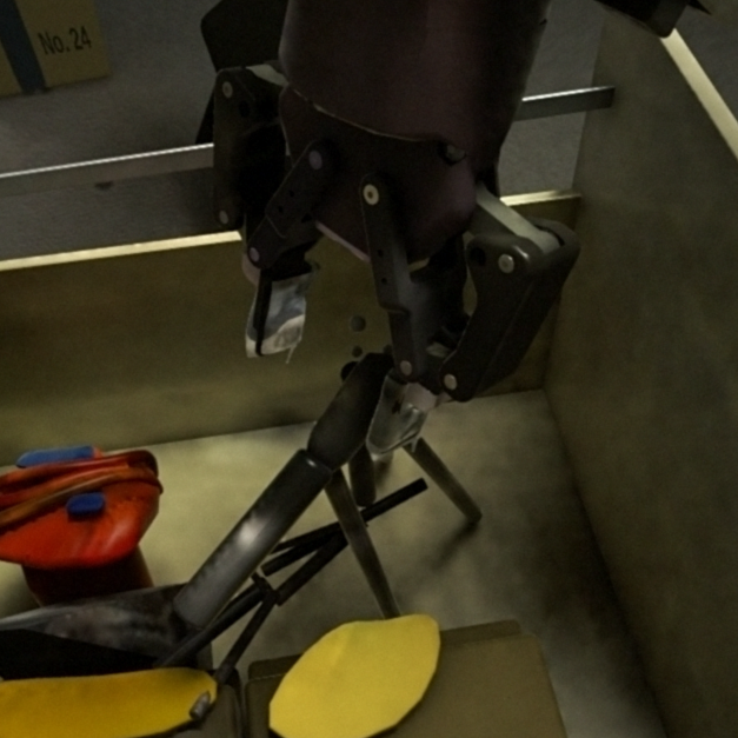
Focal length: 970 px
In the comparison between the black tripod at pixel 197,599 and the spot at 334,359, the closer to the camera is the black tripod at pixel 197,599.
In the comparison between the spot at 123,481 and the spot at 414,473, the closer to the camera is the spot at 123,481.
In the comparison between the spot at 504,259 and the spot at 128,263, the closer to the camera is the spot at 504,259.
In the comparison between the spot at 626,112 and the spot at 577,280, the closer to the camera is the spot at 626,112.
